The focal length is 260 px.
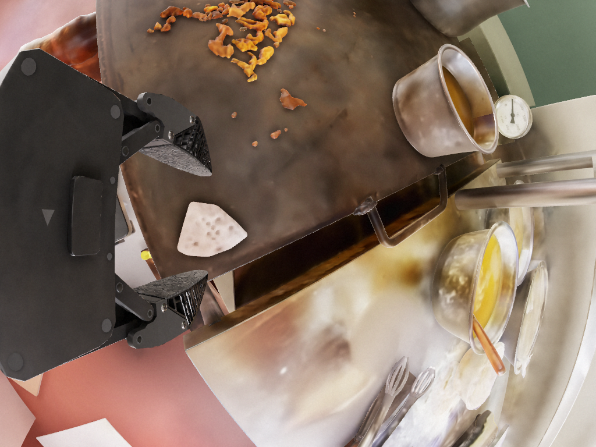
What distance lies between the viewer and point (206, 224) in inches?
8.45

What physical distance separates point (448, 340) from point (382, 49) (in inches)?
21.12

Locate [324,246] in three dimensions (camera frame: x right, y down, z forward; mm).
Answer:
(35, 31, 350)

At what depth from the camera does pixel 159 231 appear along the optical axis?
8.07 inches

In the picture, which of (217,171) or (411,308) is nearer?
(217,171)

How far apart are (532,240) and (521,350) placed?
299 millimetres

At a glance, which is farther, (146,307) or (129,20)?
(129,20)

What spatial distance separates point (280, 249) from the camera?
1.057 feet

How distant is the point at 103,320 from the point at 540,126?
2.955ft

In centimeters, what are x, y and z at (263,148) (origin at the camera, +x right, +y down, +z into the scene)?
(-3.3, -7.3, 24.6)

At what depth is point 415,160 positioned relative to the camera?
34.3 cm

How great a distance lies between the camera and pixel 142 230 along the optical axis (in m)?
0.198

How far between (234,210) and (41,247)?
19.4 centimetres

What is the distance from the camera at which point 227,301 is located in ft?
2.964

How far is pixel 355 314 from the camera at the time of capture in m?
0.323

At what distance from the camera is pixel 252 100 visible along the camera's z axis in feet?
0.792

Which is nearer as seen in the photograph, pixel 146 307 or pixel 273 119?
pixel 146 307
